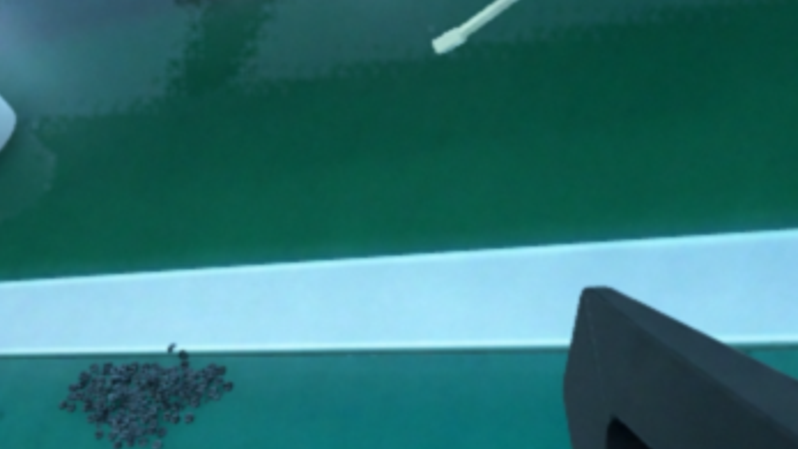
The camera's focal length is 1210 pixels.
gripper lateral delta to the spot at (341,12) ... 47mm to the right
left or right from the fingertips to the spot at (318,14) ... right
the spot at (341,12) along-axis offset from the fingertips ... 403mm
